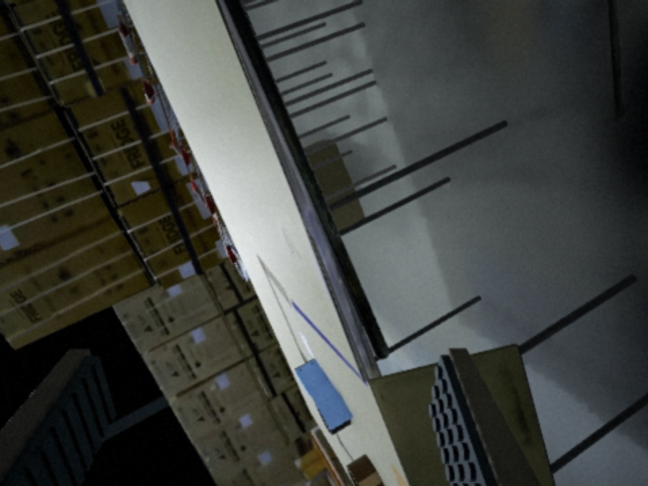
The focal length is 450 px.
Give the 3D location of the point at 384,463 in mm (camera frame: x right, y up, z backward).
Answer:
(110, -399, -809)

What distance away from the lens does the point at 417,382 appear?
2.059 feet

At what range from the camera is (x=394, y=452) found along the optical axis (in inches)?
27.07

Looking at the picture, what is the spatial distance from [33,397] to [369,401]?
646 mm

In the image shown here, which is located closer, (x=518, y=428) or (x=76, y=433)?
(x=76, y=433)

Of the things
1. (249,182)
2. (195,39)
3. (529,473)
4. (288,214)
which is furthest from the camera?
(249,182)

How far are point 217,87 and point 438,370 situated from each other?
2.249 ft

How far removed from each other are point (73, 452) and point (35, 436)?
11mm

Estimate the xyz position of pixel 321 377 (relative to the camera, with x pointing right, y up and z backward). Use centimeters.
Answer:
(-0.6, -30.0, -100.0)

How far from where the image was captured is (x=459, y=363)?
0.098 m

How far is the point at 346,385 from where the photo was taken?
0.811m

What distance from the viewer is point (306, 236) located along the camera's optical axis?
0.590 meters

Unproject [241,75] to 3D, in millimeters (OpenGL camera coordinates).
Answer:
(-98, 200, -532)

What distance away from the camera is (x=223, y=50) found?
0.558 m

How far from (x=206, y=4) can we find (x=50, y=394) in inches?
21.87

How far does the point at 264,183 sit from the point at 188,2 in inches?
10.61

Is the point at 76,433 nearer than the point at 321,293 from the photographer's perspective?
Yes

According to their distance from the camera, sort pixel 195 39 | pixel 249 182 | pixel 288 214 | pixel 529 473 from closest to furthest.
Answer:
pixel 529 473, pixel 288 214, pixel 195 39, pixel 249 182

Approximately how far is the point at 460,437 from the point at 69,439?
7.7cm

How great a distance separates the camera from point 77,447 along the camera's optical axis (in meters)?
0.093

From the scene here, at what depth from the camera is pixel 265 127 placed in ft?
1.759

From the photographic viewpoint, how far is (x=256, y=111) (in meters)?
0.543
